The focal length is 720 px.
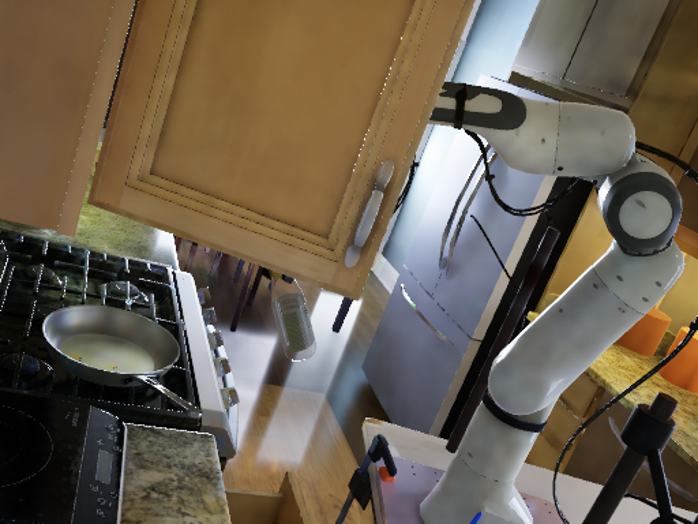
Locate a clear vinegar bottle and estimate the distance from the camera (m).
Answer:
(295, 322), 1.119 m

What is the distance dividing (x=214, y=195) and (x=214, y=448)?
694 millimetres

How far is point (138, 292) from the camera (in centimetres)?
185.3

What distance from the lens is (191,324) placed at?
174.1 centimetres

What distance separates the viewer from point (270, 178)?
0.80 m

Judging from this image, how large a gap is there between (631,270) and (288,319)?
523 mm

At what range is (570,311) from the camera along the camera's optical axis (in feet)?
3.65

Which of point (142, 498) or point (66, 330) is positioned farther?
point (66, 330)

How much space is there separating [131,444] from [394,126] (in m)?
0.81

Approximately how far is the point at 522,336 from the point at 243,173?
1.863ft

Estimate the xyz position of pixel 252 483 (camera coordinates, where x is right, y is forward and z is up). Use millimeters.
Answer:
(-373, 2779, -859)

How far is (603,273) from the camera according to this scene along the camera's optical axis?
43.01 inches

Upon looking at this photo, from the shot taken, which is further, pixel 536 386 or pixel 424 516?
pixel 424 516

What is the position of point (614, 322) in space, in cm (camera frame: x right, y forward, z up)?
(40.4, 109.1, -9.2)

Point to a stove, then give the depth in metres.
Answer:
(171, 280), 1.926 metres

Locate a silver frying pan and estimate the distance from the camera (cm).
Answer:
[97, 335], 150.9 cm

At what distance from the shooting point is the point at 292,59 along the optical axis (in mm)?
758

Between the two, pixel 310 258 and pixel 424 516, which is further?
pixel 424 516

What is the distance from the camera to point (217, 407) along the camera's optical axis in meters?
1.44

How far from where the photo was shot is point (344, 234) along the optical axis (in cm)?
80.1
